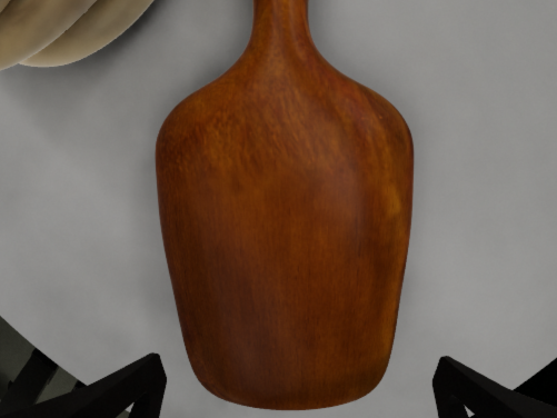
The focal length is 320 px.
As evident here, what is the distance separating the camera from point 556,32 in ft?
0.29

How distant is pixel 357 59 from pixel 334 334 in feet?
0.32

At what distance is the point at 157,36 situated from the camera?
0.11 metres

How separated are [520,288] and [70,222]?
0.25m

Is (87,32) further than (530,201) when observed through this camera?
No

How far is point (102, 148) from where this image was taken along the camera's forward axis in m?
0.13

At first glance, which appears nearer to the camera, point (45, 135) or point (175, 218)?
point (175, 218)

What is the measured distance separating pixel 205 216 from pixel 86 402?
0.06 m

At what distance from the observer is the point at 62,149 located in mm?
129

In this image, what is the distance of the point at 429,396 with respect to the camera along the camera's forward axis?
0.593ft

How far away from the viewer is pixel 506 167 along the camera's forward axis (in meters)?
0.12

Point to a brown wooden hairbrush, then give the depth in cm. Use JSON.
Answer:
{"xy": [282, 152], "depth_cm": 8.5}

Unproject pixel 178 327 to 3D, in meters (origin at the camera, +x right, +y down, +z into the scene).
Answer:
(-0.057, 0.065, 0.166)

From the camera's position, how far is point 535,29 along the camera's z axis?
91 millimetres

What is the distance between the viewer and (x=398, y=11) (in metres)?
0.10

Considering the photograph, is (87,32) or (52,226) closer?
(87,32)

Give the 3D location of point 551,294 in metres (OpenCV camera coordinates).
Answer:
(0.168, 0.050, 0.141)

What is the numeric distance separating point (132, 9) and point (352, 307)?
12.5 centimetres
